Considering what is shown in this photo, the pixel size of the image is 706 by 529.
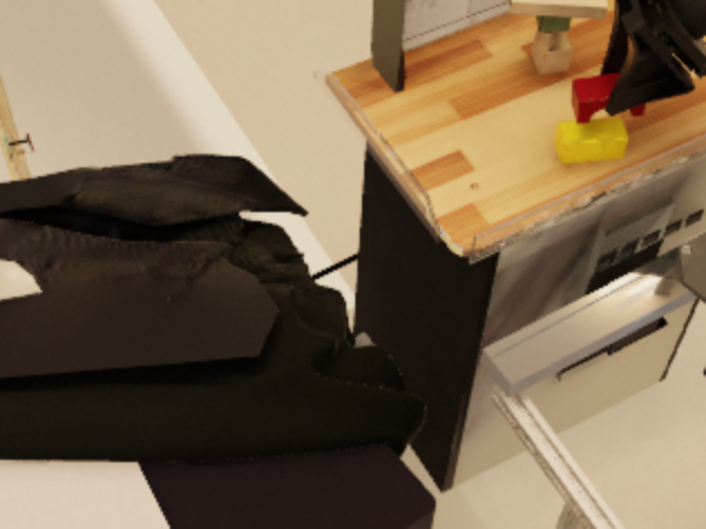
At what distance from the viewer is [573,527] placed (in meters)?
0.927

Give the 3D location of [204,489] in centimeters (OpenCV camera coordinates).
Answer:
(-12.0, 18.2, 94.6)

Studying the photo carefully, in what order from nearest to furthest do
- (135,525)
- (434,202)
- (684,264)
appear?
(135,525) < (684,264) < (434,202)

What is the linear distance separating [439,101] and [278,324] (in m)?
0.304

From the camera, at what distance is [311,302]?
1007 mm

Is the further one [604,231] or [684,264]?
[604,231]

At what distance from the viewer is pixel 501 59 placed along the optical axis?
46.59 inches

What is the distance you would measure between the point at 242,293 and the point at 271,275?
0.134 ft

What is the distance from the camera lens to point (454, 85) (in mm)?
1159

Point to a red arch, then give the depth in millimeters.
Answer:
[586, 92], 1044 millimeters

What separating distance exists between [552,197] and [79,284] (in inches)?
16.93

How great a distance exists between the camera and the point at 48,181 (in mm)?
1068

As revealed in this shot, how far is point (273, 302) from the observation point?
975mm

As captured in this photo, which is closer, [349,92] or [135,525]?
[135,525]

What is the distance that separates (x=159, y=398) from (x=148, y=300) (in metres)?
0.084

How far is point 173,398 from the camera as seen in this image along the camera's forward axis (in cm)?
96.1

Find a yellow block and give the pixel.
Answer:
(584, 146)

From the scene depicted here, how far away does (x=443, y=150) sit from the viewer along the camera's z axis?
1106 millimetres

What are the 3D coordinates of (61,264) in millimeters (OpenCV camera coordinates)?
(-253, 0, 1017)
